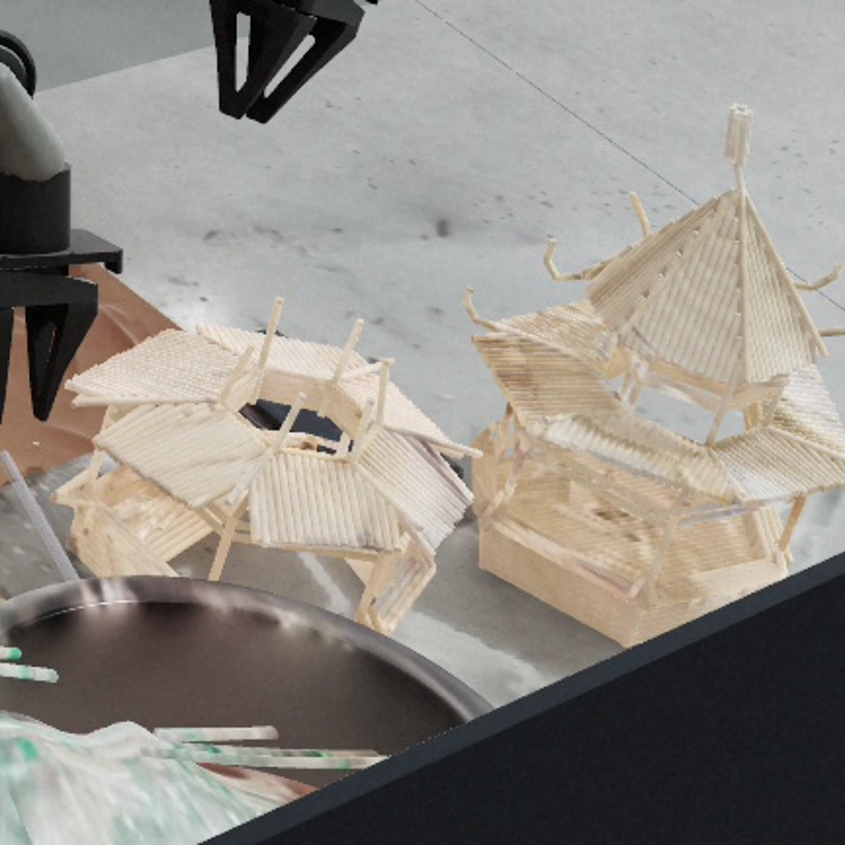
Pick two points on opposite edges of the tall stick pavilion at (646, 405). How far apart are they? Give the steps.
True size ≈ 22.0 cm
Edges: (473, 507), (807, 312)
Size in pixels = √((807 − 473)² + (507 − 312)²) = 387 px
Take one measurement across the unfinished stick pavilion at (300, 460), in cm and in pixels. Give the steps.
True size ≈ 20.7 cm
Edges: (103, 419), (473, 496)
Size in pixels = √((473 − 103)² + (496 − 419)²) = 378 px
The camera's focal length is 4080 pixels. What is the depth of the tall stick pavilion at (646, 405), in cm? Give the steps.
Depth = focal length × true size / size in pixels = 4080 × 22.0 / 387 = 231.9 cm
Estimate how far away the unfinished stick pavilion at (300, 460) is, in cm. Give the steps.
Depth = focal length × true size / size in pixels = 4080 × 20.7 / 378 = 223.4 cm
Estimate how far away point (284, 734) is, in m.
2.10
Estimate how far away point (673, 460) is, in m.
2.27
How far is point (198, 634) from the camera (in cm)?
208.1
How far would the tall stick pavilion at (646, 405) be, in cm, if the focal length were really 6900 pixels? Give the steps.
Depth = focal length × true size / size in pixels = 6900 × 22.0 / 387 = 392.2 cm
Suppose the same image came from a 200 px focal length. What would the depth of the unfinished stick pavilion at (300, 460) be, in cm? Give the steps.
Depth = focal length × true size / size in pixels = 200 × 20.7 / 378 = 11.0 cm
